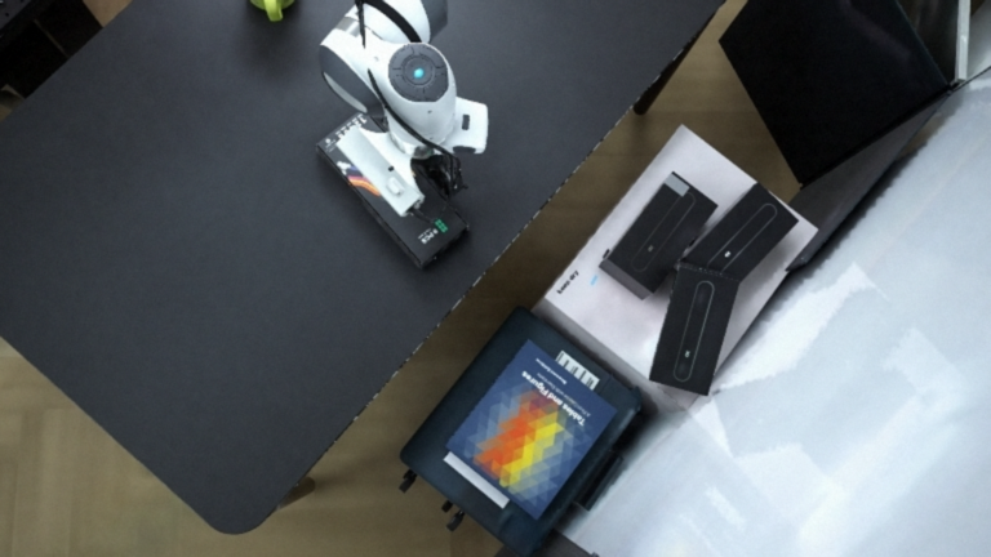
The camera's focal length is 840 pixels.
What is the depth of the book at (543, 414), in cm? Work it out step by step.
True span ~ 23.7 cm
Edge pixels: (490, 483), (574, 376)
Span in pixels = sqrt((574 - 490)**2 + (483 - 376)**2) = 136 px
Distance from the camera = focal length * true span / span in pixels = 840 * 23.7 / 136 = 146.4 cm
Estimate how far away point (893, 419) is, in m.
0.782
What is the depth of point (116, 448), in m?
1.905
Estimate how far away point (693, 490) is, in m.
1.107
